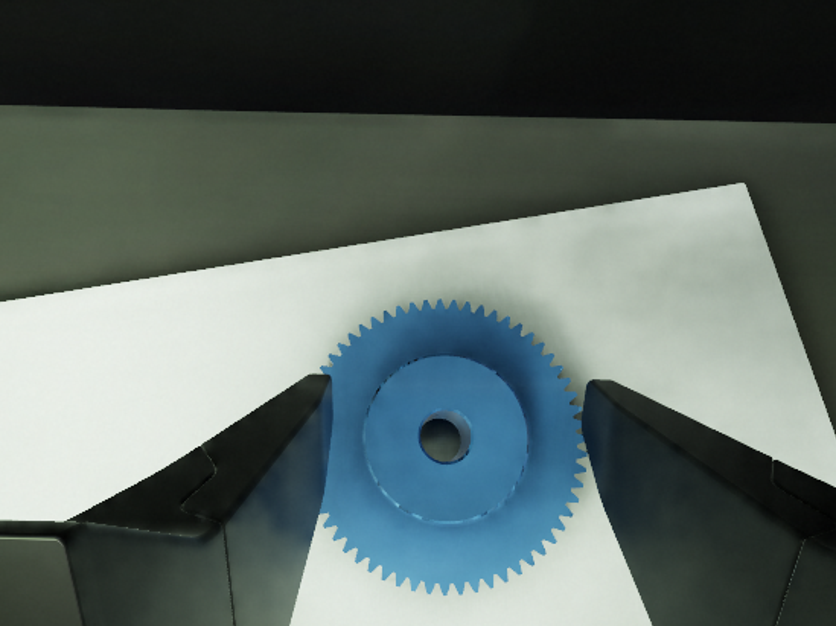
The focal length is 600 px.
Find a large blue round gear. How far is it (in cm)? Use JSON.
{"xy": [370, 486], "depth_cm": 12.7}
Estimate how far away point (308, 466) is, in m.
0.09
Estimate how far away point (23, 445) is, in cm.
14.0
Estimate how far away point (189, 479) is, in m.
0.07
